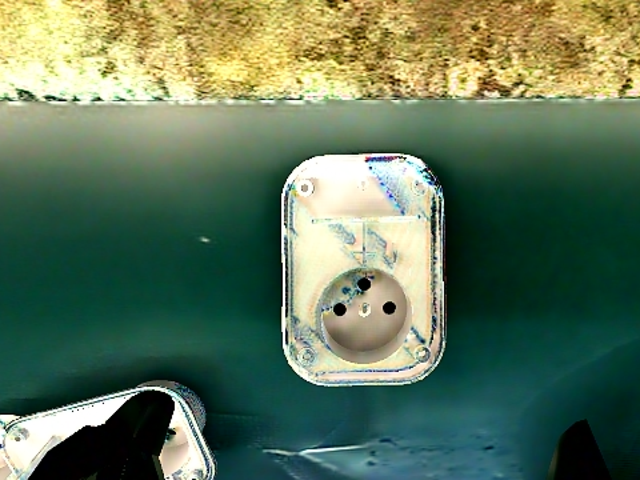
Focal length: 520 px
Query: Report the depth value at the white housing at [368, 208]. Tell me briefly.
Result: That's 7 inches.
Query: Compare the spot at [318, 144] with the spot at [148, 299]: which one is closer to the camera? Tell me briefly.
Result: The closer one is the spot at [318, 144].
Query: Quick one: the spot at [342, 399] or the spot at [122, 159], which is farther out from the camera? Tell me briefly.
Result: The spot at [342, 399].
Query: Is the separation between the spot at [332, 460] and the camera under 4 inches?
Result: no
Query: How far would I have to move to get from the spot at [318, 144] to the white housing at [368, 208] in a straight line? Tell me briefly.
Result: About 1 inch, straight-line.
